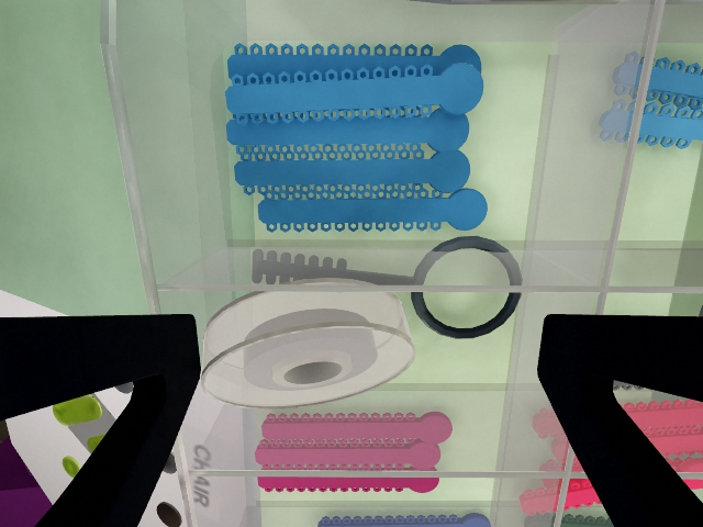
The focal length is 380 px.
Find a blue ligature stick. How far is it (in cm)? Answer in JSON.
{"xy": [453, 174], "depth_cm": 9.5}
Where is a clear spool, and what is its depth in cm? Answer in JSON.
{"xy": [238, 347], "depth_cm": 7.1}
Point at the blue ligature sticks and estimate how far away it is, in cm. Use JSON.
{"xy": [325, 96], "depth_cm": 8.7}
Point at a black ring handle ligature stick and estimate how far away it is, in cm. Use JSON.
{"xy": [433, 324], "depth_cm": 10.6}
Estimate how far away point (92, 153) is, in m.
0.116
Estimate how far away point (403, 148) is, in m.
0.094
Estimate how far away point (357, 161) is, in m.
0.095
